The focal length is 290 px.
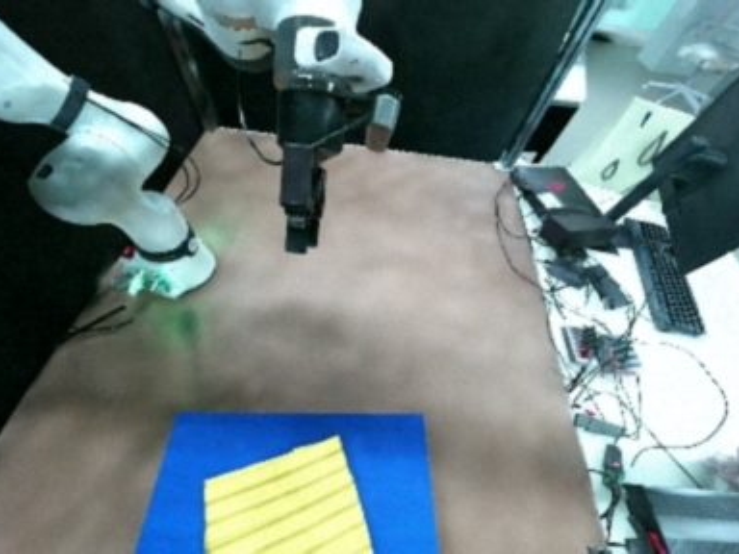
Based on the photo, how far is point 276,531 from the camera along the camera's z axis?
43.8 cm

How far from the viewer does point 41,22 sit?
540 mm

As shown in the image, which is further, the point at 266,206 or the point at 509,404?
the point at 266,206

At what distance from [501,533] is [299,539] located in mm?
386

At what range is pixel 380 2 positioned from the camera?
0.81m

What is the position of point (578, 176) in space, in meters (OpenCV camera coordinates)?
(0.804, -0.392, 1.164)

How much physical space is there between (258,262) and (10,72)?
0.54m

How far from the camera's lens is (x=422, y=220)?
0.98m

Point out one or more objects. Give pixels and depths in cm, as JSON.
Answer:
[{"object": "board", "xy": [395, 443], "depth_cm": 53.2}]

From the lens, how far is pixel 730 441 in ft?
2.32

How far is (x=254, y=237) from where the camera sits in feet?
2.84

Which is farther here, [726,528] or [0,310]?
[726,528]

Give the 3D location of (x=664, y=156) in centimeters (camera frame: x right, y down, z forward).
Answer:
(97.5, -39.9, 100.9)

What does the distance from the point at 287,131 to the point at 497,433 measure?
710mm

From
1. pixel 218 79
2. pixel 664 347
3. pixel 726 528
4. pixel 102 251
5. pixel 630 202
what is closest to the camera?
pixel 726 528

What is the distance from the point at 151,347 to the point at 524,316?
0.96 metres

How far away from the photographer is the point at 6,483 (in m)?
0.51

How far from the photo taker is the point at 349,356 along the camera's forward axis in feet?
2.31
